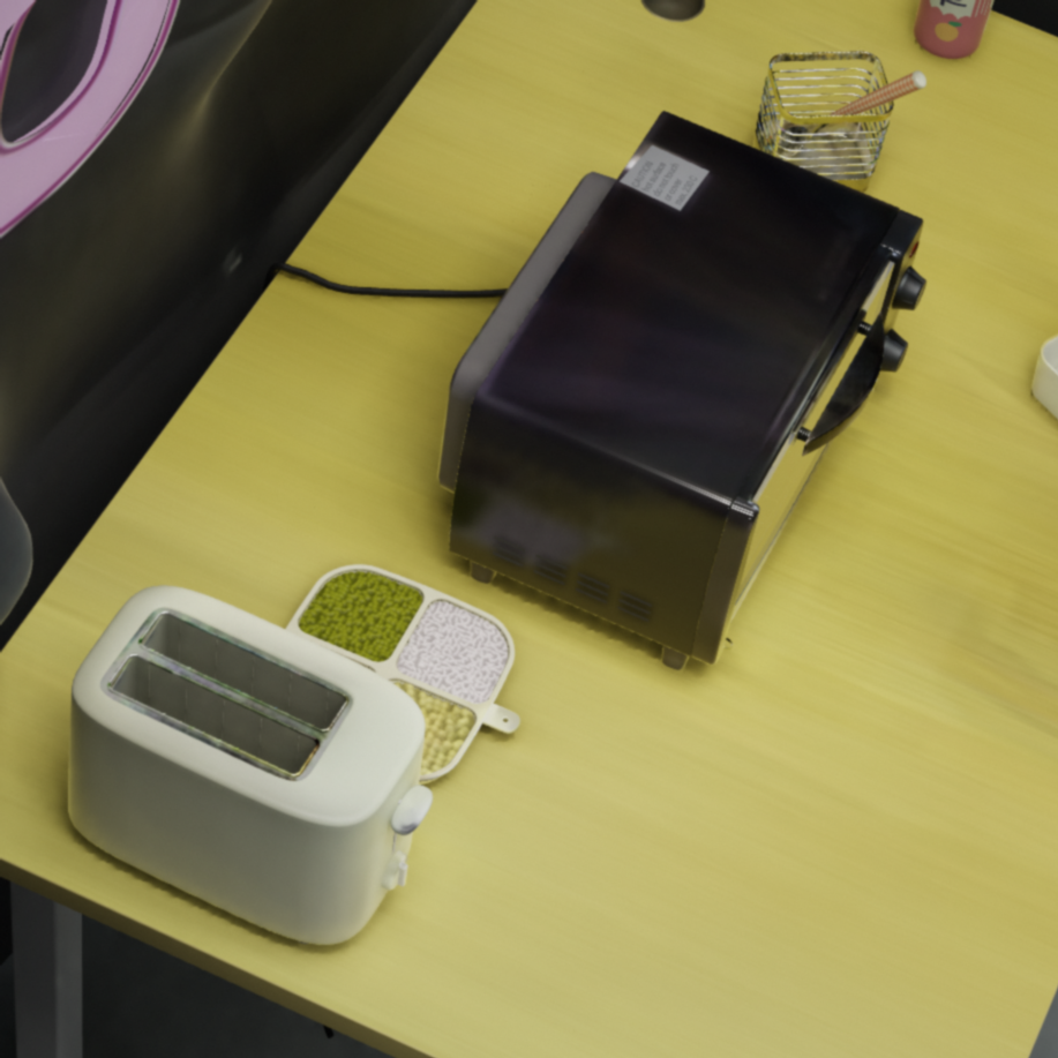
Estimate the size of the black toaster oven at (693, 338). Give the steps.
Real span: about 38.8 cm
Edge pixels: (543, 592), (797, 166)
Apparent span = sqrt((797 - 543)^2 + (592 - 166)^2) = 496 px
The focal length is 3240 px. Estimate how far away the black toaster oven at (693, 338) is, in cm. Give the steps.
Distance = focal length * real span / apparent span = 3240 * 38.8 / 496 = 253.5 cm
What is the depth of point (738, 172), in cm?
249.7
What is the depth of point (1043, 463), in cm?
263.8
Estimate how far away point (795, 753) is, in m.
2.42
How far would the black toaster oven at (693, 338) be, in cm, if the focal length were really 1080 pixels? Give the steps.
Distance = focal length * real span / apparent span = 1080 * 38.8 / 496 = 84.5 cm
